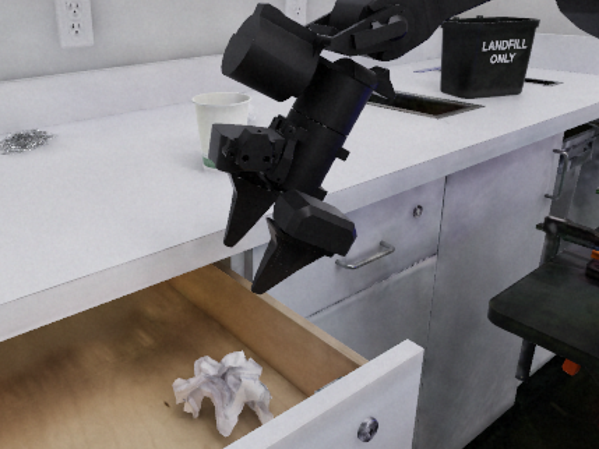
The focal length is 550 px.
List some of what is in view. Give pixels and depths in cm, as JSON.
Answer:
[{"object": "white paper", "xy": [229, 393], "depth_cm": 57.3}, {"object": "black bin", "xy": [479, 59], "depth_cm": 123.0}]

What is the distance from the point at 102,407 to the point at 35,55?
716 millimetres

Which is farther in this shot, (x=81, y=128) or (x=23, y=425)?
(x=81, y=128)

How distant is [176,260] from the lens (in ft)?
1.96

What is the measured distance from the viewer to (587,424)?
5.341 ft

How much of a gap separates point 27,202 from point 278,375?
38.2 cm

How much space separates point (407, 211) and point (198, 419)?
0.49 meters

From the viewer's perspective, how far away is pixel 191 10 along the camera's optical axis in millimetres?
1183

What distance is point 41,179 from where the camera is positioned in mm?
755

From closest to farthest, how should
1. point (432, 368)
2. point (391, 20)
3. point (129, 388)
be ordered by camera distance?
point (391, 20) < point (129, 388) < point (432, 368)

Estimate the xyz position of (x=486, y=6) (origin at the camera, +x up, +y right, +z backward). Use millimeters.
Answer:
(670, 562, -1727)

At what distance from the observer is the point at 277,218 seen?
0.44m

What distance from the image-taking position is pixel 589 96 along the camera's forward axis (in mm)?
1311

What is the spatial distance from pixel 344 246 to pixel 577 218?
1.46 m

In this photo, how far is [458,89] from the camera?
1.27 m

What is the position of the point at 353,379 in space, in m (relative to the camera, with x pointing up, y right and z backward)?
(-0.130, 0.043, -0.500)

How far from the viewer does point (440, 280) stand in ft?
3.55

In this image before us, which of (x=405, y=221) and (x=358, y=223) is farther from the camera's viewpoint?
(x=405, y=221)
